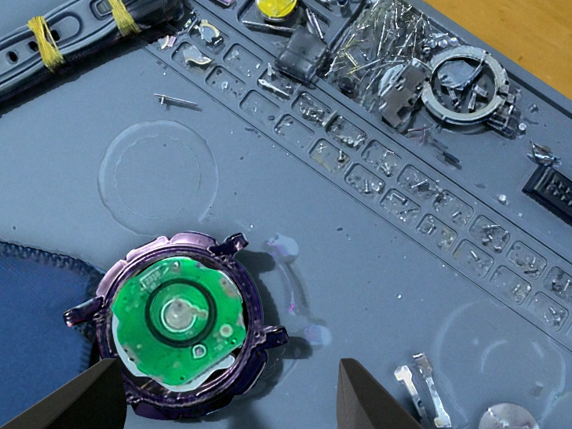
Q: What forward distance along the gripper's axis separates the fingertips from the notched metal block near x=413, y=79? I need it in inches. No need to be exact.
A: 3 inches
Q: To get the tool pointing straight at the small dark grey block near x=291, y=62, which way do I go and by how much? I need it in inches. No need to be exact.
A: right: 1 inch and up: 2 inches
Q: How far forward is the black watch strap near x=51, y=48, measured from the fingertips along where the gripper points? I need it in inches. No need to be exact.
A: 3 inches
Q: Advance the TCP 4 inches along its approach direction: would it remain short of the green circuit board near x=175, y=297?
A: no
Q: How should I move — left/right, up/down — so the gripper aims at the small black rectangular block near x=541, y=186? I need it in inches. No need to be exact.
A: right: 4 inches and up: 1 inch
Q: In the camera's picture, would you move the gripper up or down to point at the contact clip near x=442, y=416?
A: down
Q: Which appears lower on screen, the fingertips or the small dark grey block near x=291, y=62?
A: the fingertips
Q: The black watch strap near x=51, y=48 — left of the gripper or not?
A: yes
